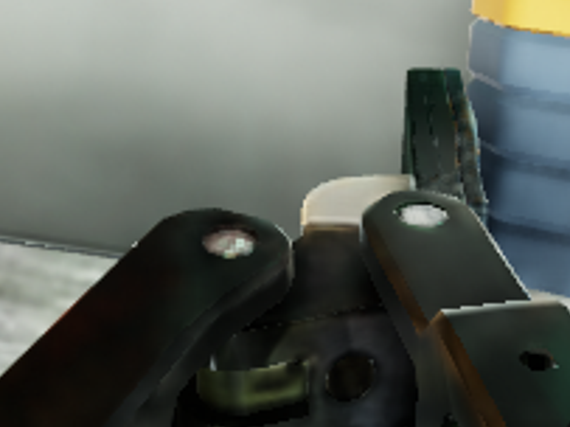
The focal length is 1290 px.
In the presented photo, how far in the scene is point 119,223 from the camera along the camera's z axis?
0.276m

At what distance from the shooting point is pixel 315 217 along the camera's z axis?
13.4 cm

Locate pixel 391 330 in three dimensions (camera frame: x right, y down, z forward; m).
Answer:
(0.010, 0.011, 0.122)

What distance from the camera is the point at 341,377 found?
127 millimetres

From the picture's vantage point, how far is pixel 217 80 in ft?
0.900

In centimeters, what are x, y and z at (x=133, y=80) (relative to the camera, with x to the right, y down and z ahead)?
(-3.2, -2.8, 27.0)

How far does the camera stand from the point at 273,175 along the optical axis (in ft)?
0.925

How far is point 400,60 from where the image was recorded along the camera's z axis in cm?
28.4

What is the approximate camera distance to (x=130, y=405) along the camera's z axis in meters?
0.099

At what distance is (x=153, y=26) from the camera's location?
26.8 centimetres

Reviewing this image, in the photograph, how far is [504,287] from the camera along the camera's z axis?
112mm

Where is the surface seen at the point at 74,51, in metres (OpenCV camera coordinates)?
(-0.043, -0.033, 0.266)
